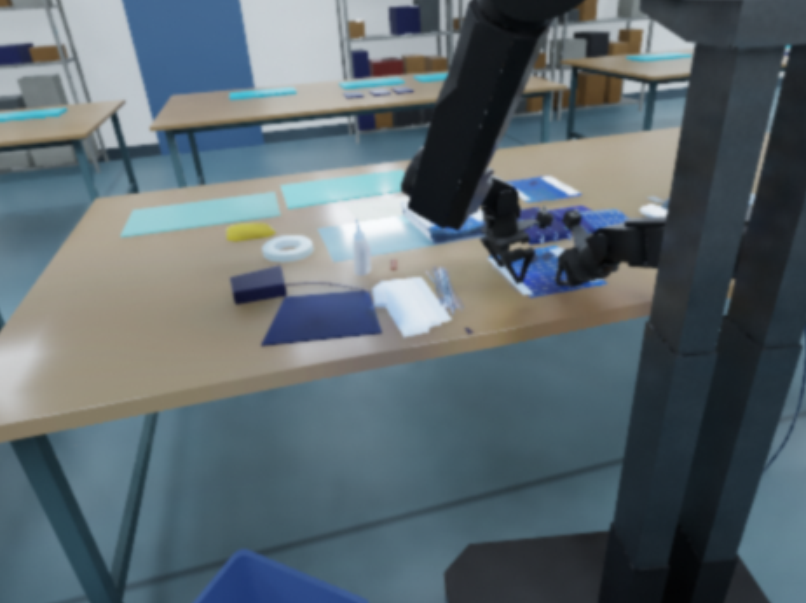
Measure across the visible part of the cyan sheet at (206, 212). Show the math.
Actual size ≈ 42.7 cm
Edge pixels: (125, 223), (277, 203)
Size in the image = √((277 − 125)² + (223 − 203)²) = 153 px
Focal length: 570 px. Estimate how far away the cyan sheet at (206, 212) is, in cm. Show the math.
Distance = focal length × actual size / size in the image = 570 × 42.7 / 153 = 159.1 cm
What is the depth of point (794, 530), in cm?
149.3
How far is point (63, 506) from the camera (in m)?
1.050
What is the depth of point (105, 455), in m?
1.882
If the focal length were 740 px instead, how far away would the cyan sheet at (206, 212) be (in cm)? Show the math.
Distance = focal length × actual size / size in the image = 740 × 42.7 / 153 = 206.5 cm
